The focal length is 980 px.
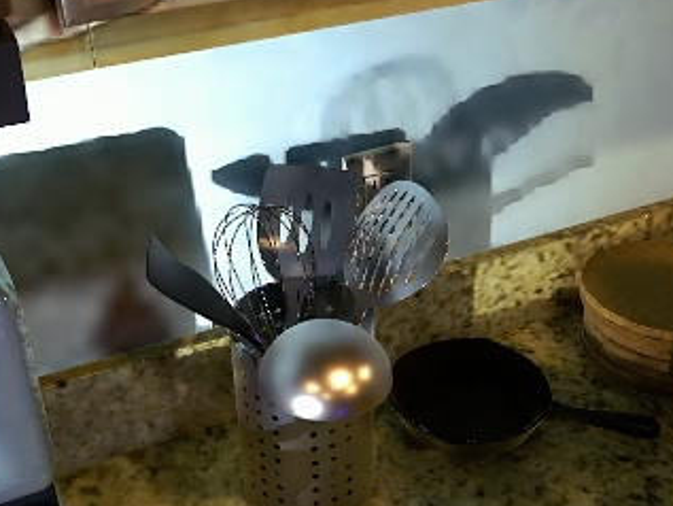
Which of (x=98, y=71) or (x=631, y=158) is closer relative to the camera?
(x=98, y=71)

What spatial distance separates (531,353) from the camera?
104.3cm

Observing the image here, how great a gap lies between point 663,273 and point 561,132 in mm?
181

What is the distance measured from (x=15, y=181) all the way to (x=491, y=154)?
45.9 cm

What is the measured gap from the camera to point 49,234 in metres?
0.810

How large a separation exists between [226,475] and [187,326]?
141 millimetres

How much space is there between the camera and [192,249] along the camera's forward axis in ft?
2.879

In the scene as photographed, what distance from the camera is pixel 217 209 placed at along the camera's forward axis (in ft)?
2.854

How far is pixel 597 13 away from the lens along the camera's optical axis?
95.6cm

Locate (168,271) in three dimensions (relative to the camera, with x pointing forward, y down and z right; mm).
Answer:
(762, 14, -131)

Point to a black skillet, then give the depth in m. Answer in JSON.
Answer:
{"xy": [499, 392], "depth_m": 0.981}

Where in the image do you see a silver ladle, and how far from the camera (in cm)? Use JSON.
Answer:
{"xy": [325, 379], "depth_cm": 63.7}

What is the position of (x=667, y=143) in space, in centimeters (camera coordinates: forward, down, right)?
(108.2, -11.9, 36.2)

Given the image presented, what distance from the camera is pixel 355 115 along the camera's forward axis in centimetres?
88.9

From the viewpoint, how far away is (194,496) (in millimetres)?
871

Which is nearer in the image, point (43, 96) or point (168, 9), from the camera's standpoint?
point (168, 9)

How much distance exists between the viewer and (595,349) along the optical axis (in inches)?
39.78

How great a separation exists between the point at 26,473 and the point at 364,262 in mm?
310
